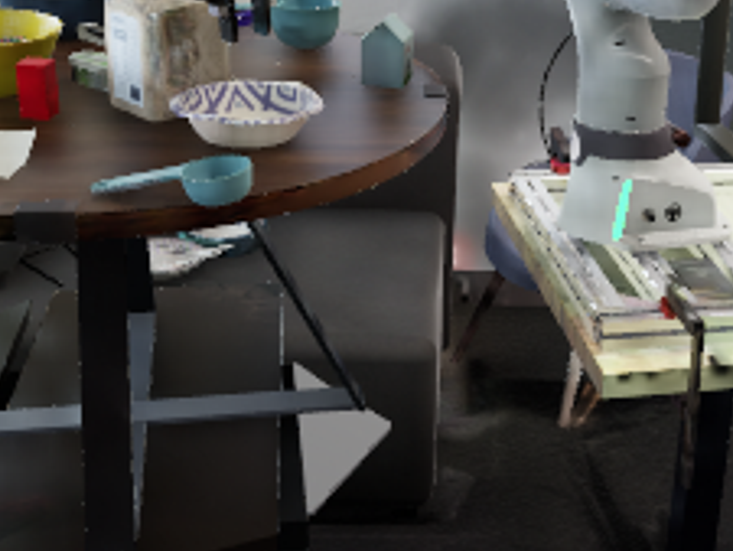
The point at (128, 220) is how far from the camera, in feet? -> 3.7
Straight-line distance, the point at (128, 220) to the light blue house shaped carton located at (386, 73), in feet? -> 1.5
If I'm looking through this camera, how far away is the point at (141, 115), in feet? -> 4.5
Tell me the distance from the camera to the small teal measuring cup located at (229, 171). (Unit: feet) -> 3.8
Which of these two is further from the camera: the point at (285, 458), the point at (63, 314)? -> point at (63, 314)
